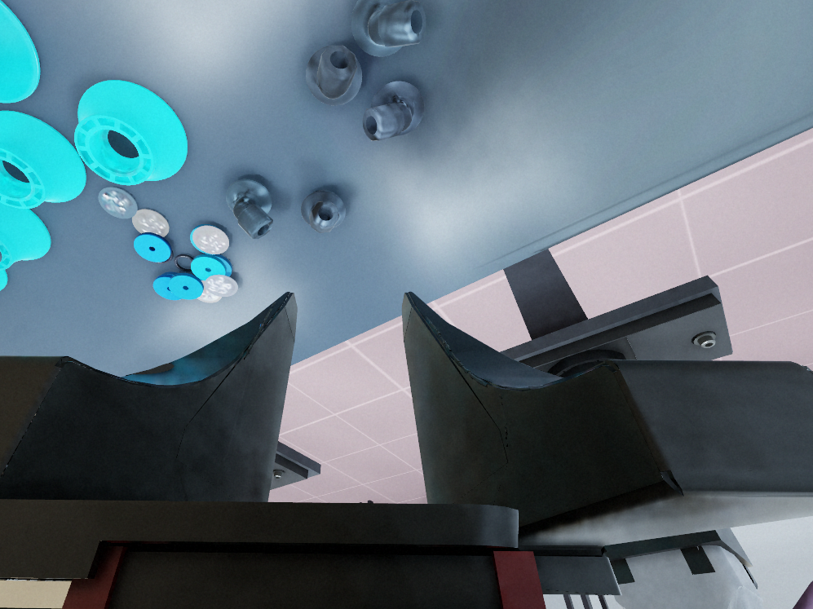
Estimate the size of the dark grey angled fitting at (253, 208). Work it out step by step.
Real size ~ 3.9 cm
Edges: (239, 180), (266, 234)
Apparent size = sqrt((266 - 239)**2 + (234 - 180)**2) = 60 px
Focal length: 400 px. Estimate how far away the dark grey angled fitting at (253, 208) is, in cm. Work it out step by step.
Distance = focal length * real size / apparent size = 400 * 3.9 / 60 = 26.0 cm
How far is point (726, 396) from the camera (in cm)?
3.2
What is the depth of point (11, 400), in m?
0.034
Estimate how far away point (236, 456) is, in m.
0.085
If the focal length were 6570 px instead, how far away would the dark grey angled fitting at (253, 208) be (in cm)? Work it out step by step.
Distance = focal length * real size / apparent size = 6570 * 3.9 / 60 = 427.1 cm
